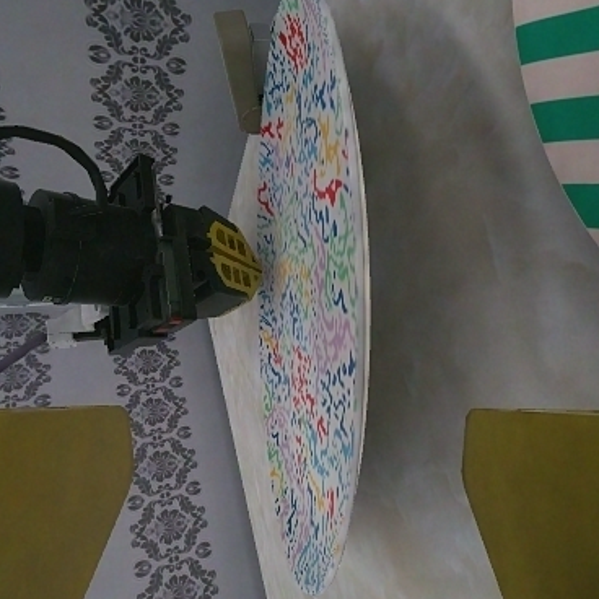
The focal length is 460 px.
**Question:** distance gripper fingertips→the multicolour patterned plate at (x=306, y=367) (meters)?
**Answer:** The gap between the jaw tips and the multicolour patterned plate at (x=306, y=367) is about 0.127 meters.

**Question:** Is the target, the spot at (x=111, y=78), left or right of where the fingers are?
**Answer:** Horizontally, the spot at (x=111, y=78) is offset from the gripper to the left.

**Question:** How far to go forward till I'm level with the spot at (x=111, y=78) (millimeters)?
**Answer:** Only counting the approach direction, the spot at (x=111, y=78) is forward of the fingertip plane by 320 millimeters.

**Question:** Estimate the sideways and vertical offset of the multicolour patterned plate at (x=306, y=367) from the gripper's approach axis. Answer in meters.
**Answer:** To line the gripper up with the multicolour patterned plate at (x=306, y=367) in its own frame, it should move 0.001 meters to the left and 0.027 meters down.

